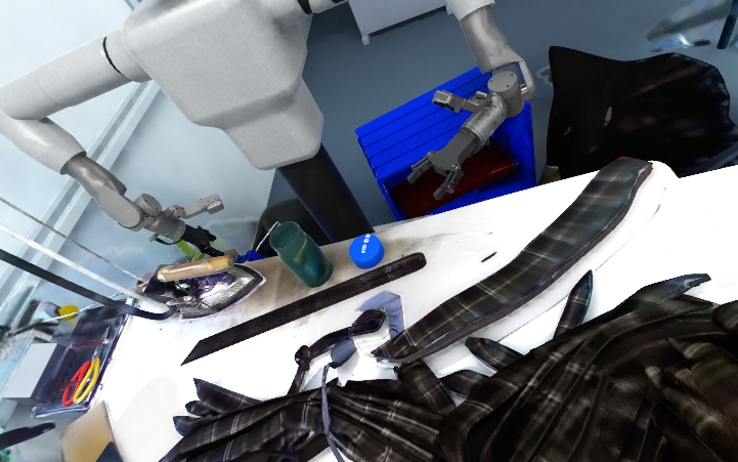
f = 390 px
Estimate the distance from the camera to pixel (532, 399). 50.7 centimeters
If you measured straight from the dark fabric strip at (337, 294) to the tan cardboard sheet at (83, 432) with a ruler, what would you get? 62.2 centimeters
What is the depth separation between the plaid strip at (617, 183) and the tan cardboard sheet at (83, 432), the farther of the two? 15.6 centimeters
So how far away from us is the dark knotted fabric tie at (375, 320) in this picture? 74.0 centimeters
What's the depth of the clothes iron at (208, 283) in this frame? 94.3 centimeters
Depth ordering question: the dark fabric strip at (337, 294) in front of pixel (93, 339) relative to the camera? yes
distance camera pixel (492, 285) 67.0 centimeters
